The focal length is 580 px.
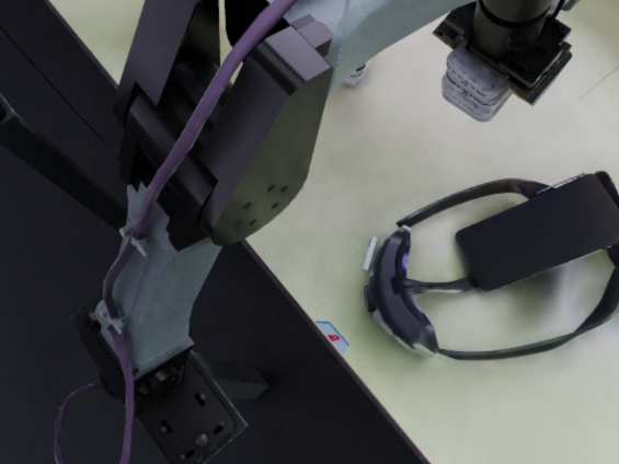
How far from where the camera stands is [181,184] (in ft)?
0.955

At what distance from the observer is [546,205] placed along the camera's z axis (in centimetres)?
60.9

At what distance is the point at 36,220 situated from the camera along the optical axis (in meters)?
1.497

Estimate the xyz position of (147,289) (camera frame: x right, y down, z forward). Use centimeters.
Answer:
(-10.5, 3.7, 38.2)

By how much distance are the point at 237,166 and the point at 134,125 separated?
3.03 inches

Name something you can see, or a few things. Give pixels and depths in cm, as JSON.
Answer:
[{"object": "black phone", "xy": [524, 233], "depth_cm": 61.6}]

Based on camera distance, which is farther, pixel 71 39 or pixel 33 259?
pixel 71 39

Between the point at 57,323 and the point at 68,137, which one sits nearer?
the point at 57,323

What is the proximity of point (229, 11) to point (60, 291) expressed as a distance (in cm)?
131.8

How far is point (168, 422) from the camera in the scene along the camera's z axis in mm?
592

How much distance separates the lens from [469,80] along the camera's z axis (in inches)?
20.88

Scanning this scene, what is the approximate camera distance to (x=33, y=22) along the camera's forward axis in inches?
65.53

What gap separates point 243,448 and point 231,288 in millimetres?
362

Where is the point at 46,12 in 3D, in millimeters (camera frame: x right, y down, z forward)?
(-757, -633, 1671)

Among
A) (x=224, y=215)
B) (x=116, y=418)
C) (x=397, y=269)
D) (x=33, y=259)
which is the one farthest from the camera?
(x=33, y=259)

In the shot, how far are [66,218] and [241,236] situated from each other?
130.8 cm

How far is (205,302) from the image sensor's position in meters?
1.414

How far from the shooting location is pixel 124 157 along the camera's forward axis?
322 mm
